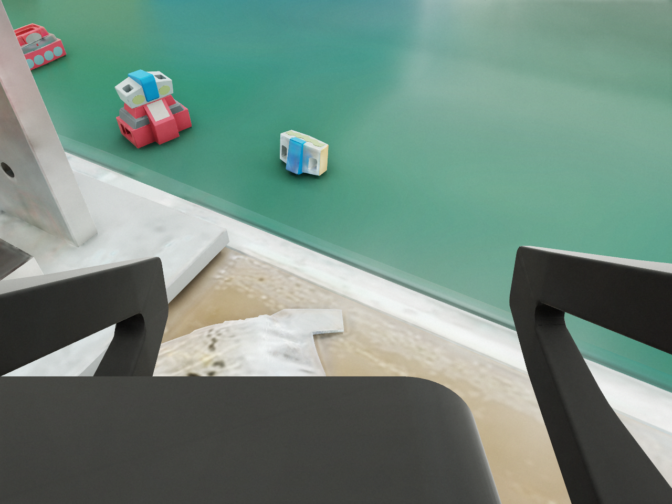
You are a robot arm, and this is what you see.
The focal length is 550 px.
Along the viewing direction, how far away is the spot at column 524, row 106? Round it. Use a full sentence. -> Measured from the camera, the spot at column 524, row 106 is 46 centimeters away.
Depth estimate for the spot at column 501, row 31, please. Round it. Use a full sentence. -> In this image, the depth of the spot at column 501, row 31 is roughly 56 centimeters.
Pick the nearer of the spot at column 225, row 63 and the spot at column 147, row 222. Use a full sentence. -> Of the spot at column 225, row 63 and the spot at column 147, row 222, the one in front from the camera's view is the spot at column 147, row 222.
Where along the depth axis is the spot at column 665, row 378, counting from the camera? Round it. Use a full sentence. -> From where the picture was taken, the spot at column 665, row 378 is about 27 centimeters away.
